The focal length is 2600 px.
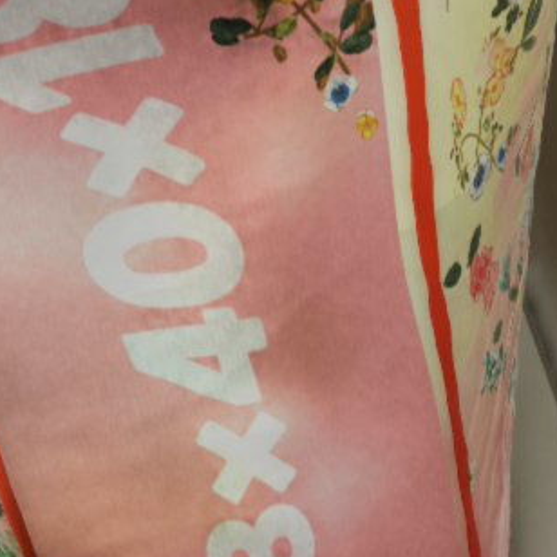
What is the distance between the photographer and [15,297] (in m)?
0.983

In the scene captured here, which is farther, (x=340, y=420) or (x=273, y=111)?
(x=340, y=420)

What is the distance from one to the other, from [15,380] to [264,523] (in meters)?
0.120

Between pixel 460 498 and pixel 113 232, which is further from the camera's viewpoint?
pixel 460 498

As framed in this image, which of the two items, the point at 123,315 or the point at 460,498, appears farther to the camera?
the point at 460,498

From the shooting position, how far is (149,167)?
3.186 feet

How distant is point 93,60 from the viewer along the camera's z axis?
3.086ft

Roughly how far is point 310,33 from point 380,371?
0.482 ft

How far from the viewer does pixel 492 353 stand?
43.16 inches

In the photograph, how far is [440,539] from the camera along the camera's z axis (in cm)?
107.6

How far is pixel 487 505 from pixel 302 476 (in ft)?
0.381

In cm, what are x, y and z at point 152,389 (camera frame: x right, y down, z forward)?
(-4.9, 4.3, 100.8)

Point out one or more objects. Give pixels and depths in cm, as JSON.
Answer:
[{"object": "floral bag", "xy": [236, 122], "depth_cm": 96.4}]

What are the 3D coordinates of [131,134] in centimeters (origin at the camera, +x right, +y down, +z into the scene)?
(-5.5, -5.3, 96.2)

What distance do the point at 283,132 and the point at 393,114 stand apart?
0.142ft

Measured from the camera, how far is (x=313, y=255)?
989 millimetres

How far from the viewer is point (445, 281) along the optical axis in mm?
1028

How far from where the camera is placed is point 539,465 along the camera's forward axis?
4.034 ft
